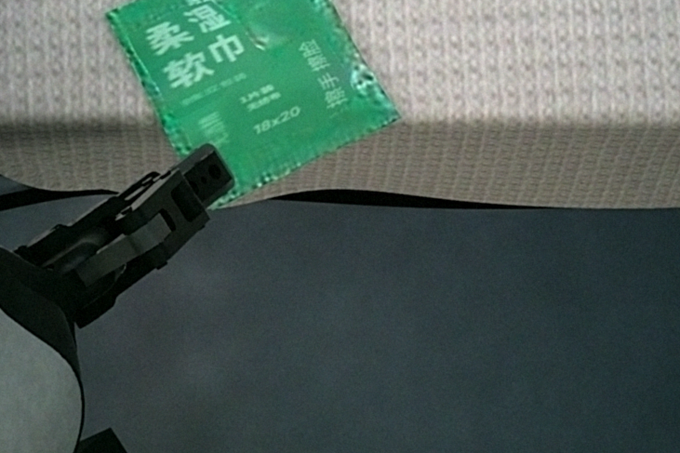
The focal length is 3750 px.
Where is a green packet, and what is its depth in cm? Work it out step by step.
Position in the image: (245, 73)
Edge pixels: (157, 115), (341, 20)
Size in the image = sqrt((341 - 157)**2 + (115 - 20)**2) = 207 px
Actual size ~ 9.1 cm
Distance = focal length * actual size / size in the image = 3750 * 9.1 / 207 = 164.9 cm
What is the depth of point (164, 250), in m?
1.469
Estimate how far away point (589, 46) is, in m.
1.648
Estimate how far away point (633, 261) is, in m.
2.367
